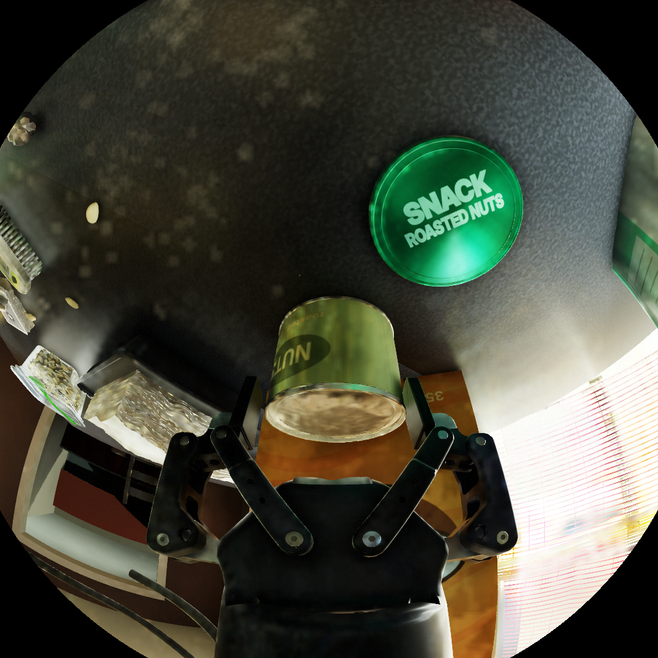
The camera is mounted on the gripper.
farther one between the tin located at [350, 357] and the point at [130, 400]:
The point at [130, 400]
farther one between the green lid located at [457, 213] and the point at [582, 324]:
The point at [582, 324]
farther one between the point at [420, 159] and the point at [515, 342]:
The point at [515, 342]
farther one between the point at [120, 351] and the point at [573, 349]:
The point at [573, 349]
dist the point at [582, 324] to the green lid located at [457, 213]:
205 millimetres
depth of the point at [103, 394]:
211 millimetres
